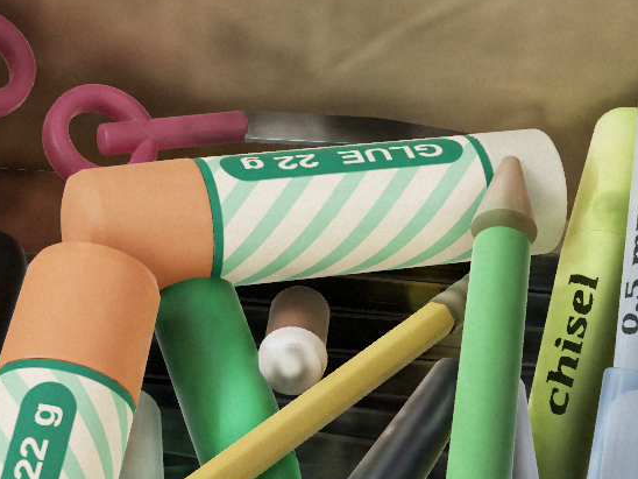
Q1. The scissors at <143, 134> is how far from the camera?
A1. 46.0 cm.

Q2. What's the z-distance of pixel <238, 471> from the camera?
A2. 39.2 cm.

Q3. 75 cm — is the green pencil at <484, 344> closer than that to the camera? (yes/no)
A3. Yes.

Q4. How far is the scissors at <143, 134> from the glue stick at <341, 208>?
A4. 5.2 cm.

